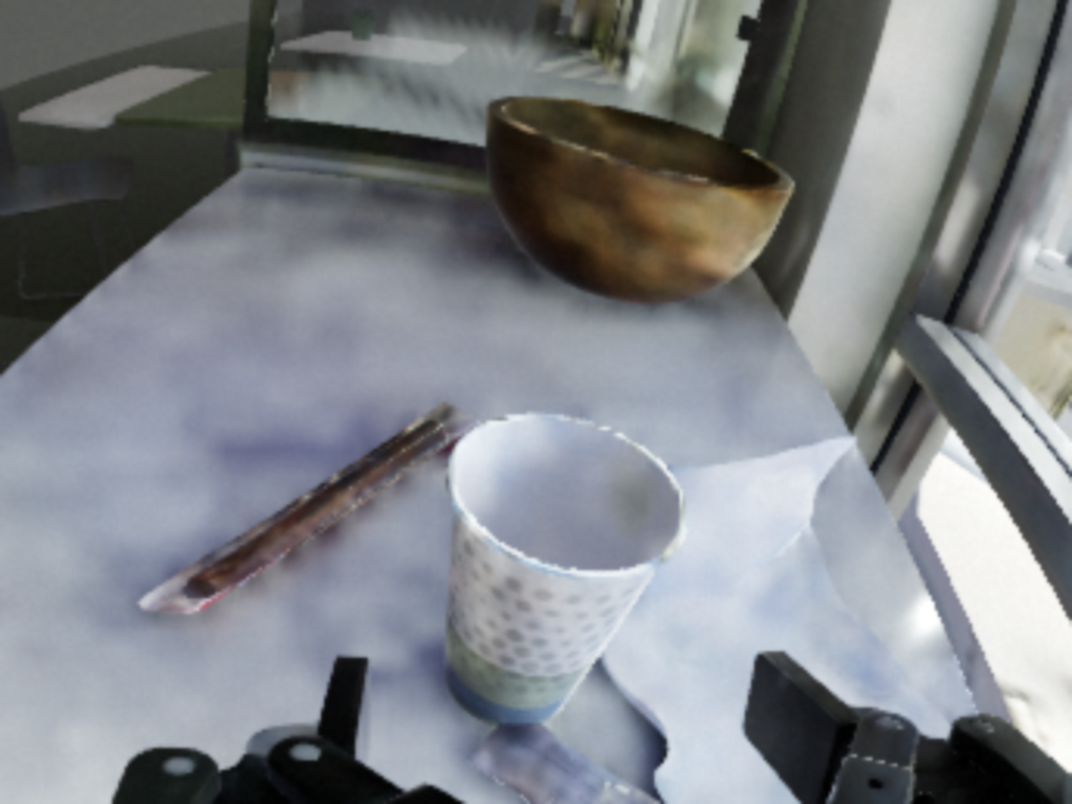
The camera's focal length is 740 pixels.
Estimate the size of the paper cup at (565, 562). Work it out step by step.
Actual span ≈ 12.1 cm
Endpoints: (563, 706), (568, 417)
Span in pixels = √((568 - 563)² + (706 - 417)²) = 289 px
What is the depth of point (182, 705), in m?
0.290
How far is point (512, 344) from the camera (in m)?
0.577
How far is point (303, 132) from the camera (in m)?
0.877
